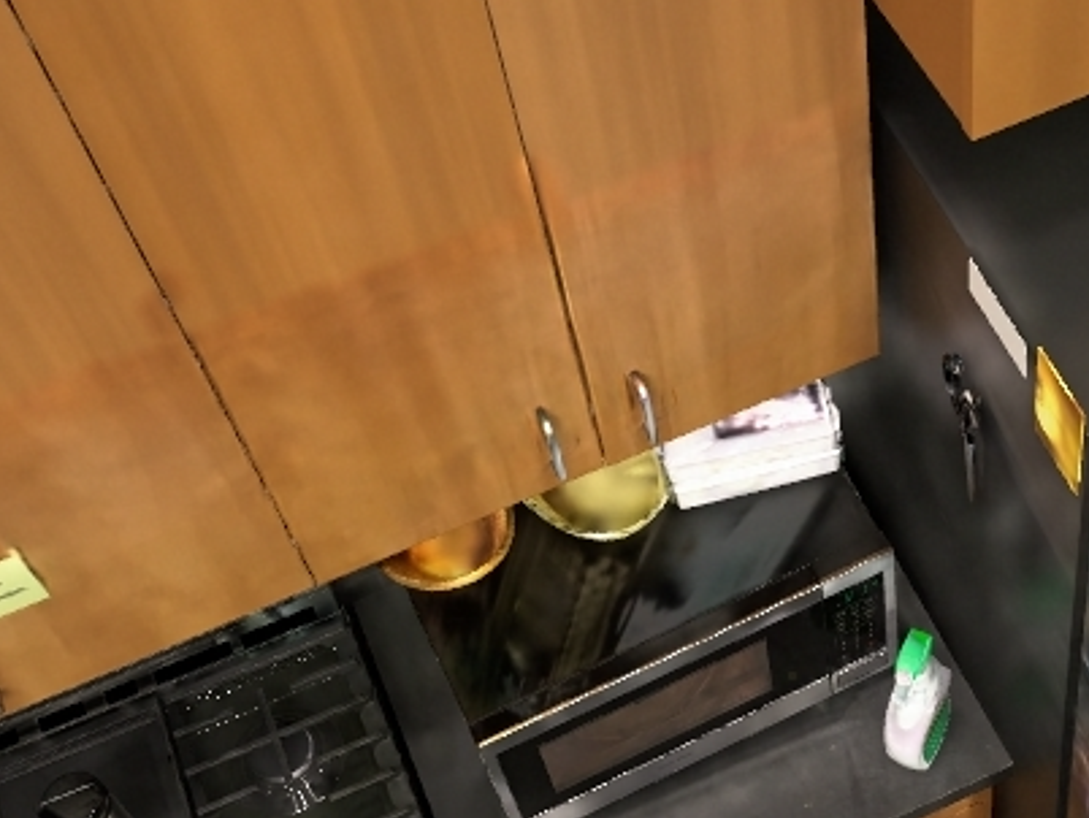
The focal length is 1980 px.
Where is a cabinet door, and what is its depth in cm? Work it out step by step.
Location: (675, 226)
Endpoints: (528, 172), (867, 84)
Size in pixels = √((867 − 528)² + (172 − 84)²) = 350 px
Physical size ≈ 34.8 cm
Distance from the camera = focal length × physical size / size in pixels = 1980 × 34.8 / 350 = 196.9 cm
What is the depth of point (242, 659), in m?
2.590
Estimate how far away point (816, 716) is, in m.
2.584
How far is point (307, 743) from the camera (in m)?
2.545
